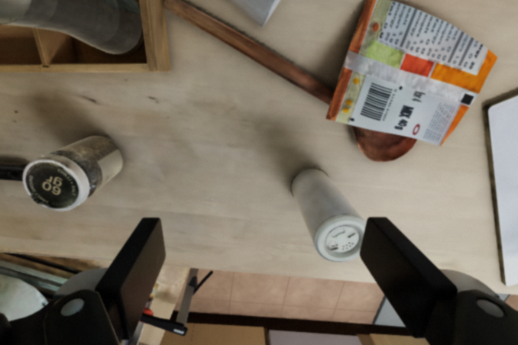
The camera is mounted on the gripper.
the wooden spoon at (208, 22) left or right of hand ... left
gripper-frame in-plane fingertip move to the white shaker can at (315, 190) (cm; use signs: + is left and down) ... (-6.9, +5.0)
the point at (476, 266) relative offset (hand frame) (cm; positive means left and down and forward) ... (-34.4, +20.6, +18.6)
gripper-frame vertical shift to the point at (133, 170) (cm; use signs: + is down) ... +5.1
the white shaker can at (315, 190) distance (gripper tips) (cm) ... 15.5
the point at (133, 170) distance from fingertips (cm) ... 24.1
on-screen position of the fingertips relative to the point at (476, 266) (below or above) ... above
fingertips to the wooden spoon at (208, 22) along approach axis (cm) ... 17.2
